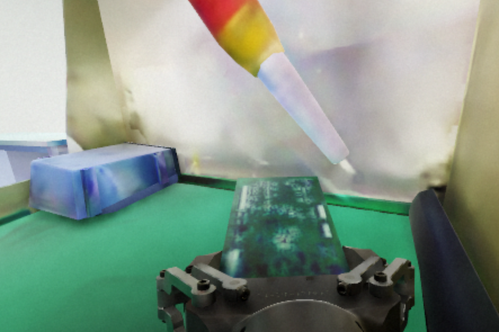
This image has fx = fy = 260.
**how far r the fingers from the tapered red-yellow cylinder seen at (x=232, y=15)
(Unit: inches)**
approx. 9.7 inches

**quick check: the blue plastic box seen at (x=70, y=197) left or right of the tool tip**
left

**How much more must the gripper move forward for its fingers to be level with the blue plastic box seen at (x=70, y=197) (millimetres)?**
approx. 152 millimetres

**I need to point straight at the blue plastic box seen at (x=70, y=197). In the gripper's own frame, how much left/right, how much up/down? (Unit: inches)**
left: 11.5 inches and up: 1.2 inches

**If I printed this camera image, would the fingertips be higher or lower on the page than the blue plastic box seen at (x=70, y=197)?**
lower

